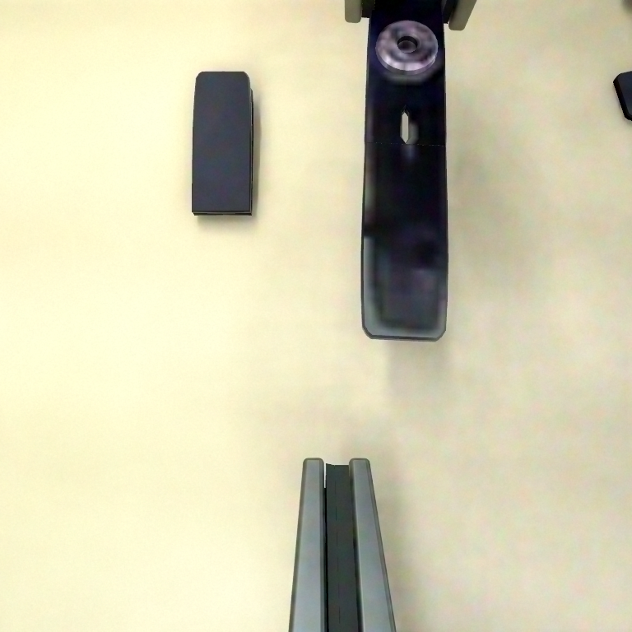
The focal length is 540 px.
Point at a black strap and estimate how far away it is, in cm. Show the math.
Position in the image: (230, 173)
Endpoints: (223, 70), (223, 215)
Span in the image = 215 - 70 = 145 px
True span ≈ 4.8 cm
Depth = focal length · true span / span in the image = 540 · 4.8 / 145 = 17.9 cm
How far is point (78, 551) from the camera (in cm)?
16.0
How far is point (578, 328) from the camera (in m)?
0.17
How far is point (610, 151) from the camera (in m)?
0.18
